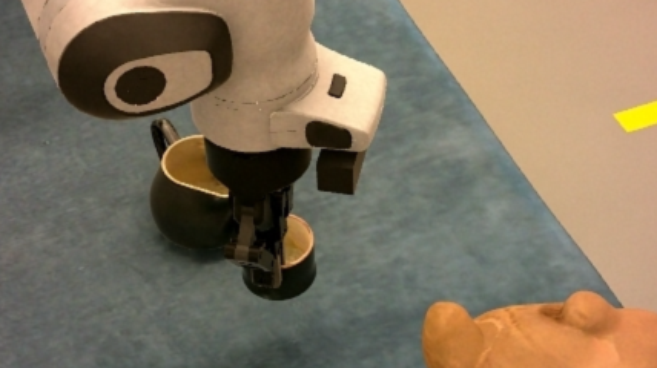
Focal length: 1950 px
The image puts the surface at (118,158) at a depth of 5.6 feet.
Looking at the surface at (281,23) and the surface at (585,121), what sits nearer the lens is the surface at (281,23).
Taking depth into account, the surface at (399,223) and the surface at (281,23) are 1.4 feet apart.
